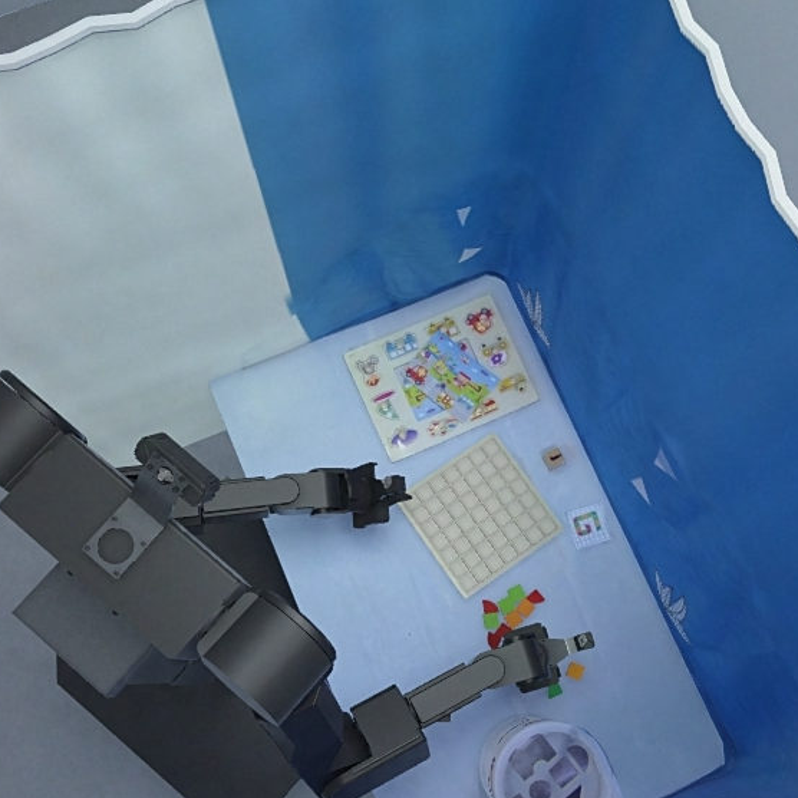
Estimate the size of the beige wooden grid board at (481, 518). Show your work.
True size ≈ 21.8 cm
Edges: (444, 465), (515, 565)
Size in pixels = sqrt((515 - 444)^2 + (565 - 465)^2) = 123 px
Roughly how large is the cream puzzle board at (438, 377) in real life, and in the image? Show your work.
True size ≈ 29.4 cm
Edges: (367, 409), (513, 345)
Size in pixels = sqrt((513 - 367)^2 + (409 - 345)^2) = 159 px
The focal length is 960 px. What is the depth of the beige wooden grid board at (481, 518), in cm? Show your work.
Distance from the camera = focal length * true size / size in pixels = 960 * 21.8 / 123 = 170.1 cm
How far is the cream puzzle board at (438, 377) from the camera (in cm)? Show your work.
Distance from the camera = focal length * true size / size in pixels = 960 * 29.4 / 159 = 177.5 cm
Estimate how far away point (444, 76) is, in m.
1.126
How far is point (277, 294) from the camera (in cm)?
150.0
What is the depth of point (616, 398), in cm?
143.6
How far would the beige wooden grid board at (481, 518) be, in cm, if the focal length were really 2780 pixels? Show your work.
Distance from the camera = focal length * true size / size in pixels = 2780 * 21.8 / 123 = 492.7 cm
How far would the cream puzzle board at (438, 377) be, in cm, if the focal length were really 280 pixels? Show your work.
Distance from the camera = focal length * true size / size in pixels = 280 * 29.4 / 159 = 51.8 cm
